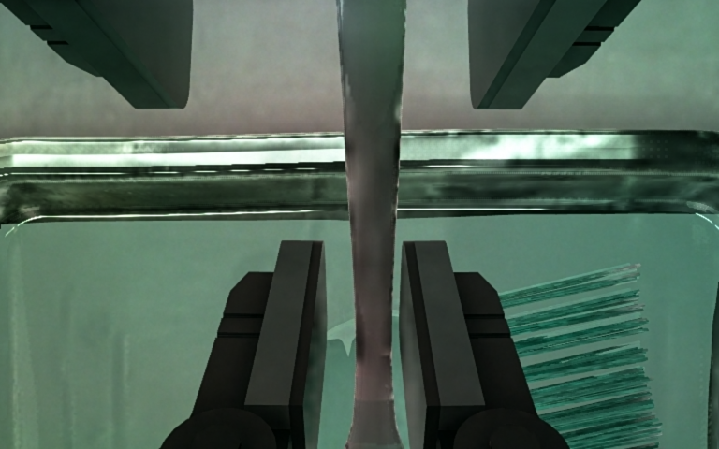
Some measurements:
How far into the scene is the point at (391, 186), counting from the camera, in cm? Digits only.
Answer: 10.8
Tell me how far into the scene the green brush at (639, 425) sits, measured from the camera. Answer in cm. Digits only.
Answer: 18.4
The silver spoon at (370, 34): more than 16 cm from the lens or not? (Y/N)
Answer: N
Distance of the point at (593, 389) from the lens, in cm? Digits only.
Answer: 18.4
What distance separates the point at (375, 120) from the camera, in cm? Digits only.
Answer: 10.7
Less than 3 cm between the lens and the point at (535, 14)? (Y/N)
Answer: N
